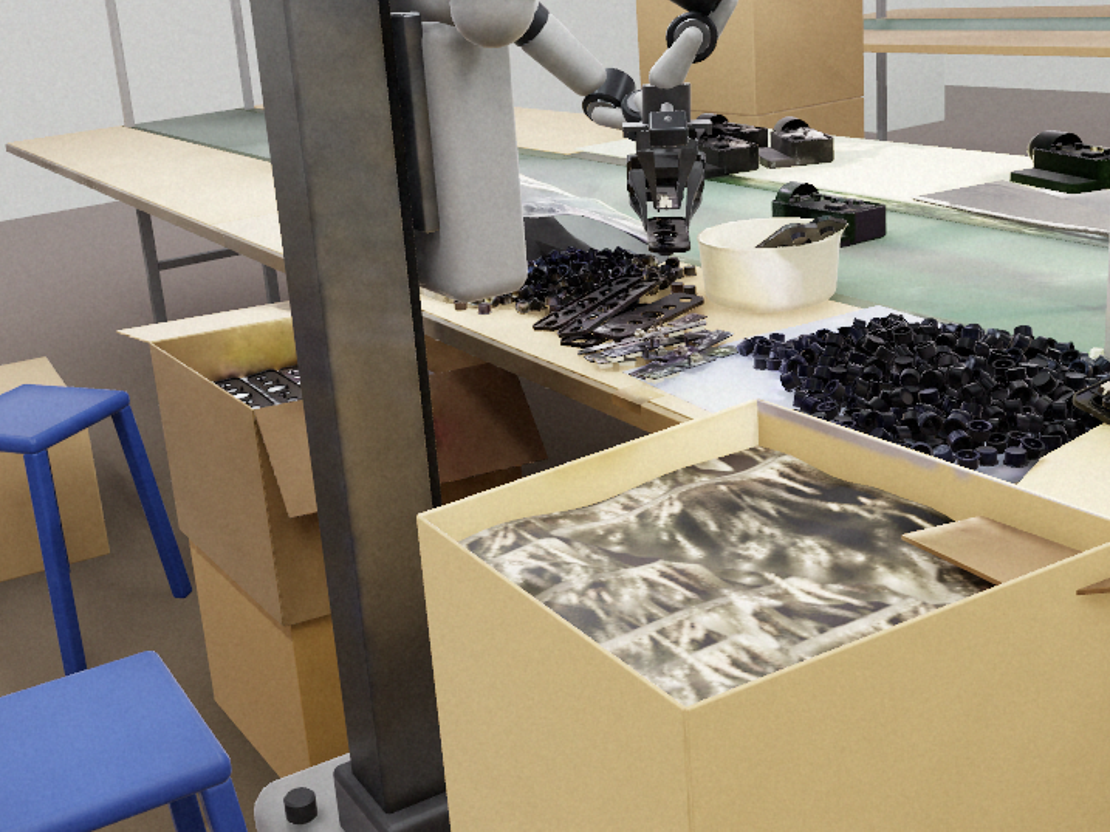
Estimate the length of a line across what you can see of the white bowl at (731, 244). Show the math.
True size ~ 16.6 cm
Edge pixels: (701, 264), (837, 264)
Size in pixels = 837 - 701 = 136 px
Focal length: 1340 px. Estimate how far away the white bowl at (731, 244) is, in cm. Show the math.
Depth = focal length * true size / size in pixels = 1340 * 16.6 / 136 = 163.6 cm
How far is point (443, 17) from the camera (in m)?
1.30
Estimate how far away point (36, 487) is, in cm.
240.6
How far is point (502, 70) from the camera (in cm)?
134.1
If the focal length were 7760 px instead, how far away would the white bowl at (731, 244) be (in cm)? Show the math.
Depth = focal length * true size / size in pixels = 7760 * 16.6 / 136 = 947.2 cm
